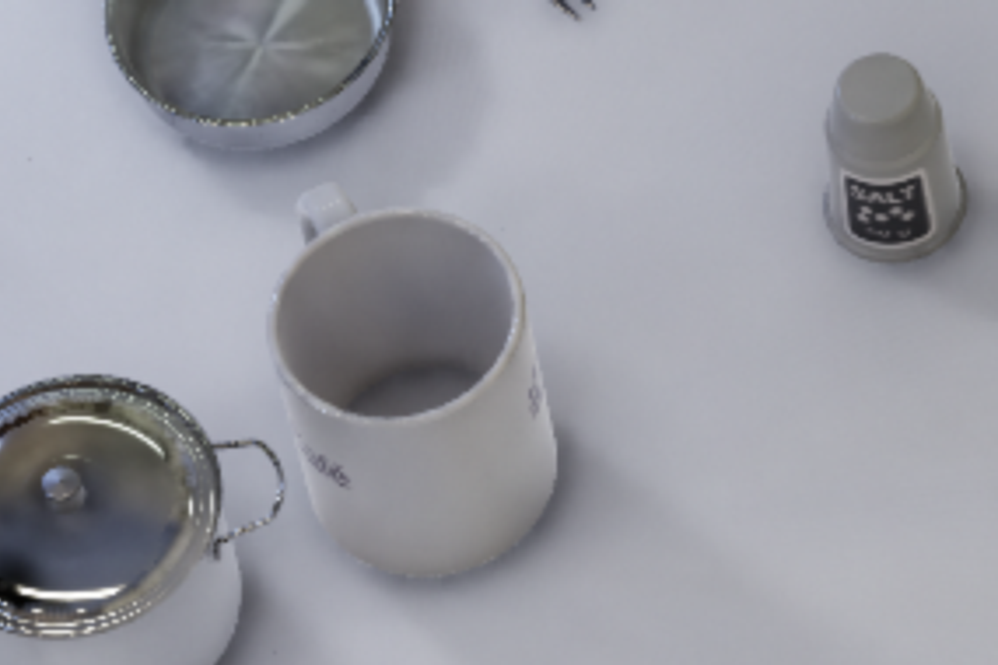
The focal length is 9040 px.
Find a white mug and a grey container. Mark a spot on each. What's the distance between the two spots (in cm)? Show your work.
White mug: at (449, 411), depth ~ 284.6 cm
Grey container: at (915, 204), depth ~ 293.1 cm
Gap across the image ~ 17.3 cm
Depth gap = 293.1 - 284.6 = 8.5 cm
Distance = sqrt(gap across the image**2 + depth gap**2) = sqrt(17.3**2 + 8.5**2) = 19.3 cm
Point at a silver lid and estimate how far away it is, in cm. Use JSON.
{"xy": [36, 530], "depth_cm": 287.6}
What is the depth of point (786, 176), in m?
2.979
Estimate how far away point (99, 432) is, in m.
2.890
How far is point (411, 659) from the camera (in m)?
2.918
